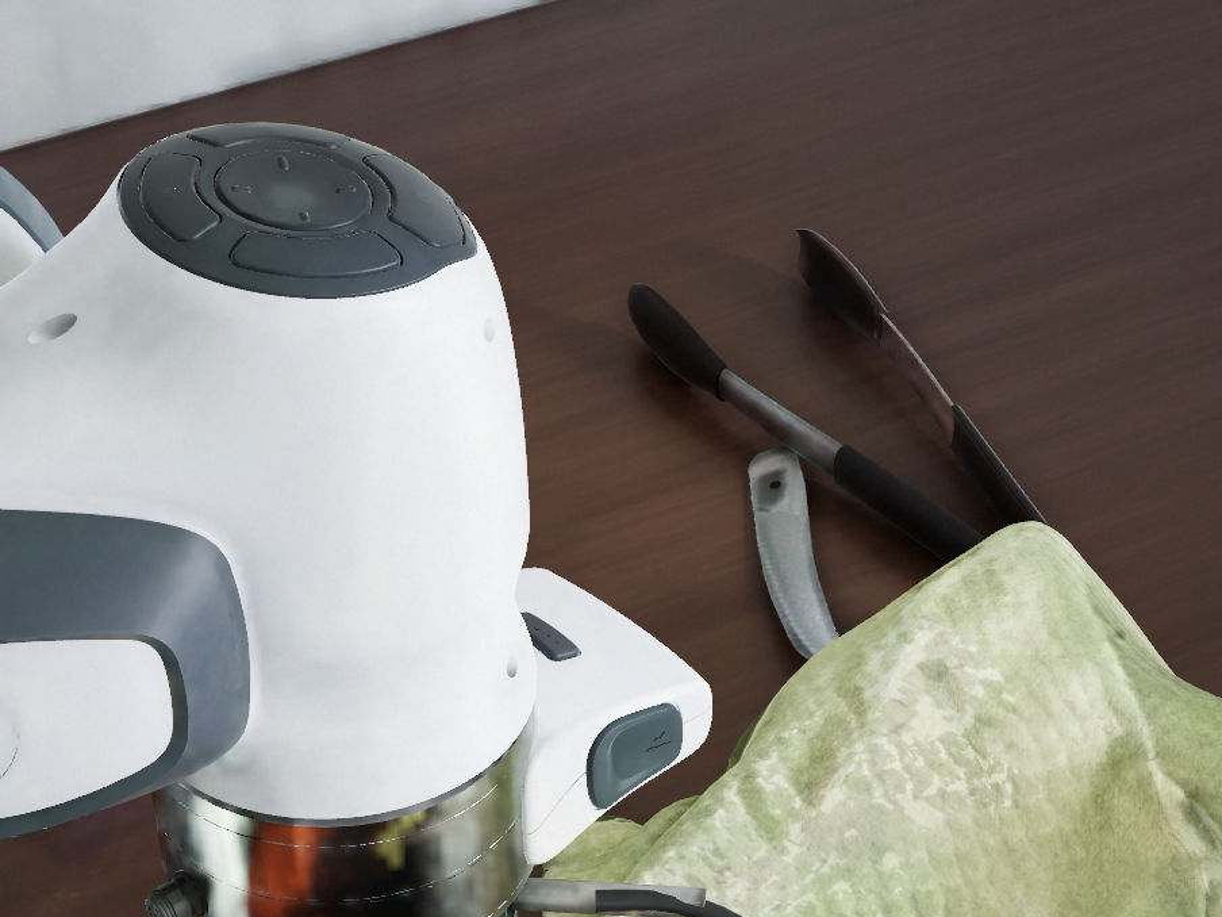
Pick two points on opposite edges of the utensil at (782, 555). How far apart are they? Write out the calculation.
Actual size: about 2.1 cm
Endpoints: (759, 561), (812, 549)
Size in the image = sqrt((812 - 759)^2 + (561 - 549)^2) = 54 px
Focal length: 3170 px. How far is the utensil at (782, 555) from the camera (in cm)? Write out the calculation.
Distance from the camera = focal length * actual size / size in the image = 3170 * 2.1 / 54 = 123.3 cm
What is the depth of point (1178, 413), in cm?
132.0
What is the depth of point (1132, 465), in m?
1.292
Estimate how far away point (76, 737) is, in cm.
62.4
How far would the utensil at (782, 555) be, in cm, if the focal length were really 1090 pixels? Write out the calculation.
Distance from the camera = focal length * actual size / size in the image = 1090 * 2.1 / 54 = 42.4 cm
